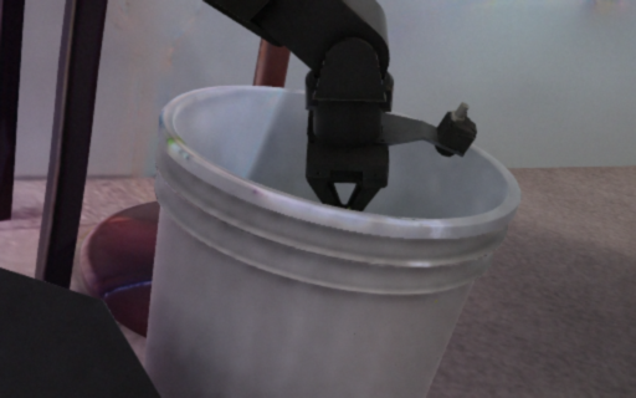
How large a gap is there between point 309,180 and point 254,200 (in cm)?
11.5

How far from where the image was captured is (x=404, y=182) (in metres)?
0.824

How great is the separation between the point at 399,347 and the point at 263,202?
0.553ft

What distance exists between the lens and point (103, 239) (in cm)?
115.9

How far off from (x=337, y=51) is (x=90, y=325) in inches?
10.46

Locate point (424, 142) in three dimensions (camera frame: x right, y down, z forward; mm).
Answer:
(107, -57, 806)

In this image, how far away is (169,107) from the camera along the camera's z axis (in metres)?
0.682

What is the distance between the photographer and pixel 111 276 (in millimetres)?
1070

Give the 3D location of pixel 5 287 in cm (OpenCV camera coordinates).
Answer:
(-23.1, 6.6, 59.5)

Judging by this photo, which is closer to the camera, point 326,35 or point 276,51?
point 326,35

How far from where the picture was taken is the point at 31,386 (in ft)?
1.644

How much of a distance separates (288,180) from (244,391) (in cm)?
27.3

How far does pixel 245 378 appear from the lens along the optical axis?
0.630m

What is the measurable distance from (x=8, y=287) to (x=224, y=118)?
0.271 meters

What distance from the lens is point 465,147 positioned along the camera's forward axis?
66.3cm

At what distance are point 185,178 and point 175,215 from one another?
3.4 centimetres

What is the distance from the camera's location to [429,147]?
803 mm

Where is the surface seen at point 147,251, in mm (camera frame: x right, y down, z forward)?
(-241, 74, 1133)

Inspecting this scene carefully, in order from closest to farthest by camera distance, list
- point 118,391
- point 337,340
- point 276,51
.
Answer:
point 118,391 < point 337,340 < point 276,51

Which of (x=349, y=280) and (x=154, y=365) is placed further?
(x=154, y=365)

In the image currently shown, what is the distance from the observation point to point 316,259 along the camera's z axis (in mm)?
576

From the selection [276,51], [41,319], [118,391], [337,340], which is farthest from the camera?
[276,51]

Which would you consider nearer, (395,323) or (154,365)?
(395,323)
